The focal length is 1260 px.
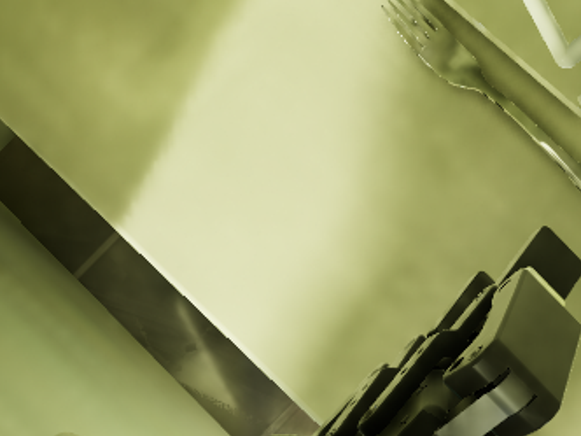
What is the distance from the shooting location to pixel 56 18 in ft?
2.482

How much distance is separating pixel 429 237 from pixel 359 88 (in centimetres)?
9.6

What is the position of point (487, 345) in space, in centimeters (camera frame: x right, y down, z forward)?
(5.4, 3.5, 34.1)

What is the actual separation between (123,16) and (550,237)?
1.282 feet

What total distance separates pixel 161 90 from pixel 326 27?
0.334ft

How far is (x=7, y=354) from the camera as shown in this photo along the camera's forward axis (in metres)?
0.945

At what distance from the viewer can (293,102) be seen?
723 millimetres

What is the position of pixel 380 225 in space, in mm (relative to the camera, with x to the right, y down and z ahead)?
(50, 4, 699)

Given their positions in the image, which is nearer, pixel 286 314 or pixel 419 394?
pixel 419 394

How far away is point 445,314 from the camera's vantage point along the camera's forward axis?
1.467 feet

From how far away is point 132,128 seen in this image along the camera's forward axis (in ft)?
2.408

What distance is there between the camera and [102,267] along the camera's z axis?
1.576 meters

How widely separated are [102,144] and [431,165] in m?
0.190

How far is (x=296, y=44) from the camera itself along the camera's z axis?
730 millimetres

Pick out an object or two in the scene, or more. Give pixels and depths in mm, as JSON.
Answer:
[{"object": "fork", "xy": [445, 63], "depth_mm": 710}]

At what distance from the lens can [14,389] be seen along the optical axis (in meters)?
0.875

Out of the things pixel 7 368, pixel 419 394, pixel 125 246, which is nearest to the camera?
pixel 419 394
